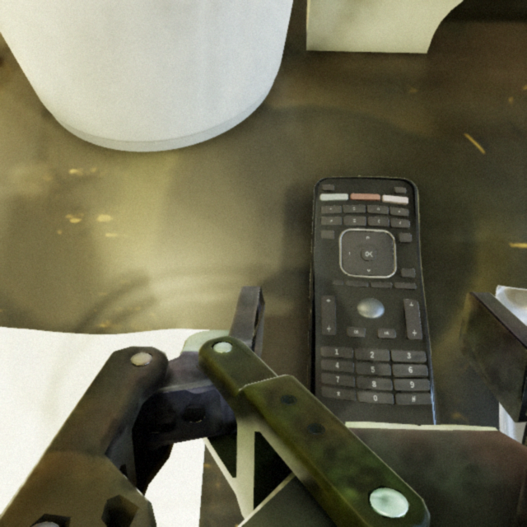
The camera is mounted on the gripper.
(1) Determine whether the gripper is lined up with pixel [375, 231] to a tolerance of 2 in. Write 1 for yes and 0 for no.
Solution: 1
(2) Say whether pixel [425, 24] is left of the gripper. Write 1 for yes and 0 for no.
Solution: 0
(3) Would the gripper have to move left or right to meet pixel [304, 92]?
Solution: left
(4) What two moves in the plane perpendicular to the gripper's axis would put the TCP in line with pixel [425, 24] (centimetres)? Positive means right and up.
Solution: [6.6, 10.2]
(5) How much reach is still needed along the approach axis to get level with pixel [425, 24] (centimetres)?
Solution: 19.8
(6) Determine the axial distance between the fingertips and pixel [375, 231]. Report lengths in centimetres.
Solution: 7.7
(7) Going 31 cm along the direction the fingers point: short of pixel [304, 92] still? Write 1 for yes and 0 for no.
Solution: 0
